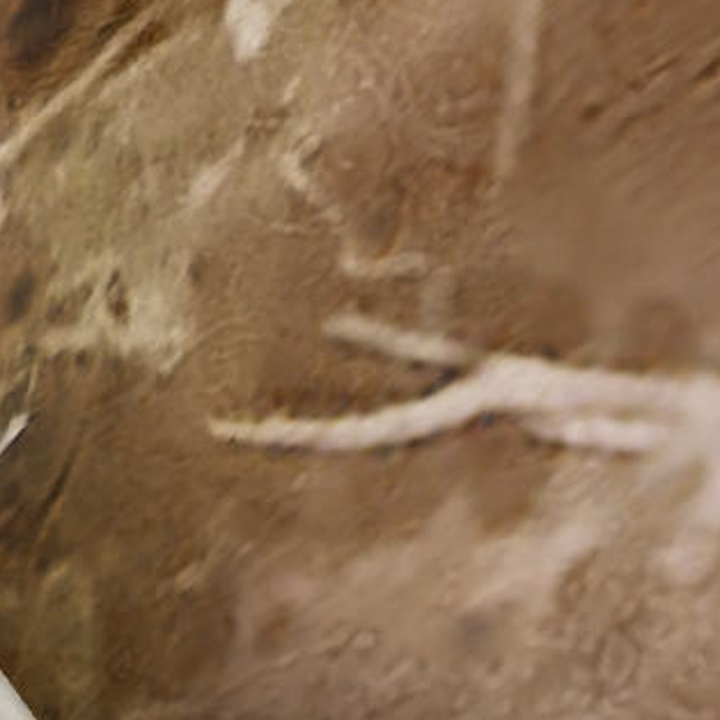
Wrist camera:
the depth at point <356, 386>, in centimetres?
About 22.2 centimetres.
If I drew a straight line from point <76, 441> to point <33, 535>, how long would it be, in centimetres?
Somewhere around 1.7 centimetres.
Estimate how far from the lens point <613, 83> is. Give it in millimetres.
Maybe 221 millimetres.
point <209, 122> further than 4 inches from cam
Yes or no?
Yes.
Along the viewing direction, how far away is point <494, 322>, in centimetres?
Its depth is about 21.4 centimetres.
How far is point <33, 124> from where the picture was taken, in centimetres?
I'd say 29.0 centimetres.
